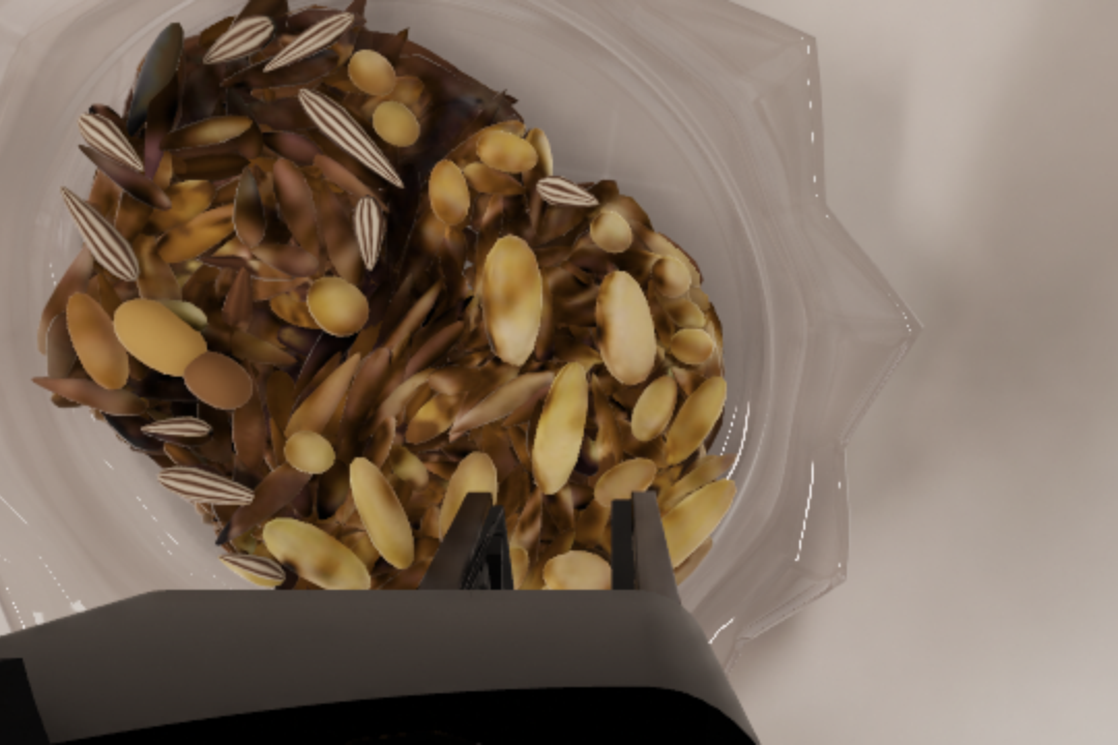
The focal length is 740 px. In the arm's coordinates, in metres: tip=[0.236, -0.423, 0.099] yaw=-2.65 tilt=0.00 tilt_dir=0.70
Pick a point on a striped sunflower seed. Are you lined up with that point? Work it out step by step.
Striped sunflower seed: pixel (110, 241)
Going straight down, the gripper lands at: (573, 463)
Error right in the image ≈ -0.089 m
Error up in the image ≈ 0.044 m
Image right, in the arm's axes = (cos(yaw), sin(yaw)) = (cos(-2.65), sin(-2.65)) = (-0.882, -0.472)
Image up, in the arm's axes = (-sin(yaw), cos(yaw)) = (0.472, -0.882)
Move = error right × image right + error up × image up = -0.089 × (-0.882, -0.472) + 0.044 × (0.472, -0.882) = (0.099, 0.003) m
Target = tip + move = (0.236, -0.423) + (0.099, 0.003) = (0.335, -0.420) m
Distance to move = √(0.099² + 0.003²) = 0.099 m
Lined up (within 0.02 m)? 0.099 ≥ 0.02, so no
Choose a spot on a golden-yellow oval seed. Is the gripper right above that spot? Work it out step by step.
Golden-yellow oval seed: pixel (510, 274)
Going straight down, the gripper lands at: (573, 463)
Error right in the image ≈ -0.011 m
Error up in the image ≈ 0.038 m
Image right, in the arm's axes = (cos(yaw), sin(yaw)) = (cos(-2.65), sin(-2.65)) = (-0.882, -0.472)
Image up, in the arm's axes = (-sin(yaw), cos(yaw)) = (0.472, -0.882)
Move = error right × image right + error up × image up = -0.011 × (-0.882, -0.472) + 0.038 × (0.472, -0.882) = (0.028, -0.028) m
Target = tip + move = (0.236, -0.423) + (0.028, -0.028) = (0.264, -0.451) m
Distance to move = √(0.028² + (-0.028)²) = 0.040 m
Lined up (within 0.02 m)? 0.040 ≥ 0.02, so no
